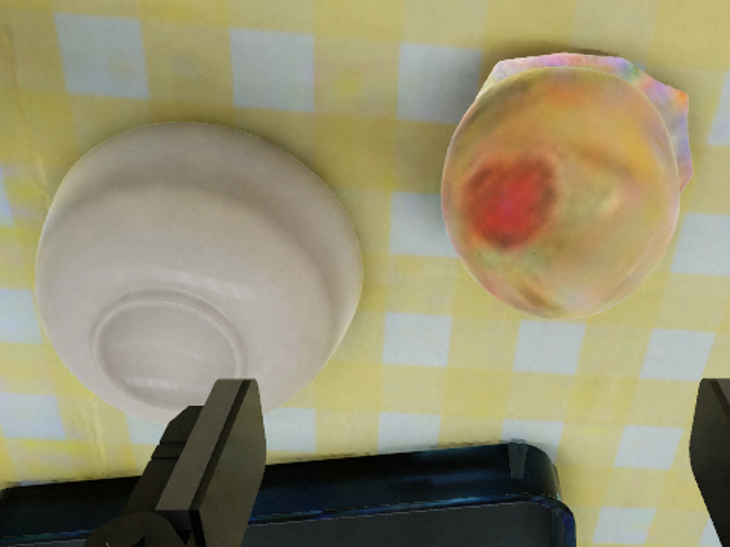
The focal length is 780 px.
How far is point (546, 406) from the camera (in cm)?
34.5
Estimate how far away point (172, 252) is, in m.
0.240
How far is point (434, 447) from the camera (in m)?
0.357
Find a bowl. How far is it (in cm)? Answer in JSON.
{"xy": [171, 280], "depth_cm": 24.2}
